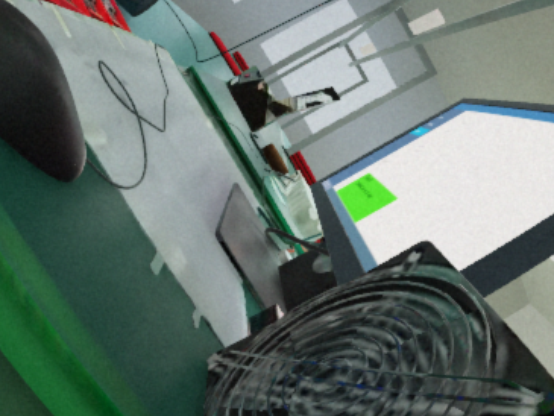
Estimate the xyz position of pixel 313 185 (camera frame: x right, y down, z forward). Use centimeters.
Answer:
(5.5, -3.3, 72.8)

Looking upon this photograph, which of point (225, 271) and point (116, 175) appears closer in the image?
point (116, 175)

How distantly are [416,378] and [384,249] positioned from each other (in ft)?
0.68

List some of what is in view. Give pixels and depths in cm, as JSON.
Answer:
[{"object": "black angular machine", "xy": [261, 116], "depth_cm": 134.6}, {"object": "black fan", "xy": [402, 400], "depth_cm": 17.0}]

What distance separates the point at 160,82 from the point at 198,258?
264mm

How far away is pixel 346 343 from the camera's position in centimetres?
22.6

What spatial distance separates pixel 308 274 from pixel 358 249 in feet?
0.39

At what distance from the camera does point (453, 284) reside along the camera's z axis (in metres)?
0.20

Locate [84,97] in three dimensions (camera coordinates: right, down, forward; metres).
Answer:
(-0.121, -0.071, 0.283)

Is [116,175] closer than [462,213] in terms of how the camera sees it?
Yes

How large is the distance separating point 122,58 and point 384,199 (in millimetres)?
295

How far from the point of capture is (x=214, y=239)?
0.40 meters

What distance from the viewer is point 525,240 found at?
10.58 inches

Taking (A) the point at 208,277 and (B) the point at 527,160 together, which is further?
(B) the point at 527,160

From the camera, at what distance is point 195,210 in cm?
38.8

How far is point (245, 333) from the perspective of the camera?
0.34 metres

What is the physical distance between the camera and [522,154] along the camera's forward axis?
0.39 metres

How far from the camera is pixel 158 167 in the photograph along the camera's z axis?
0.35 meters
